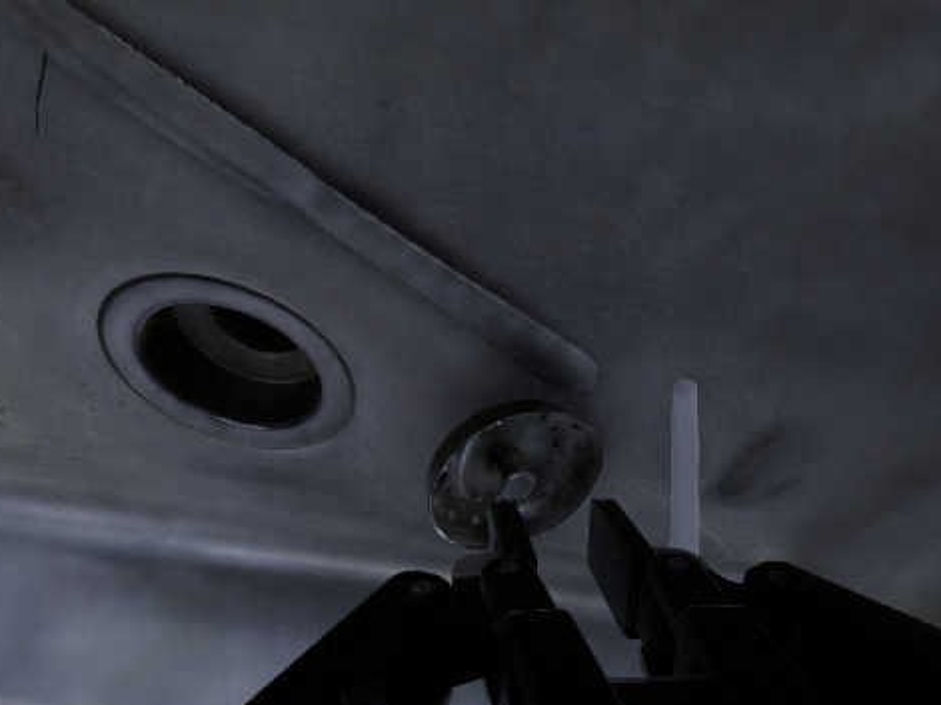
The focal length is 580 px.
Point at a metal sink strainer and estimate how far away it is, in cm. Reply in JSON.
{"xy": [480, 450], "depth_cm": 25.0}
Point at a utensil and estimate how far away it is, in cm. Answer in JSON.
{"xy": [198, 120], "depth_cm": 16.7}
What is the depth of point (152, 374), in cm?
27.9
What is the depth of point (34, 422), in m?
0.305
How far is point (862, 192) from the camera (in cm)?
16.1
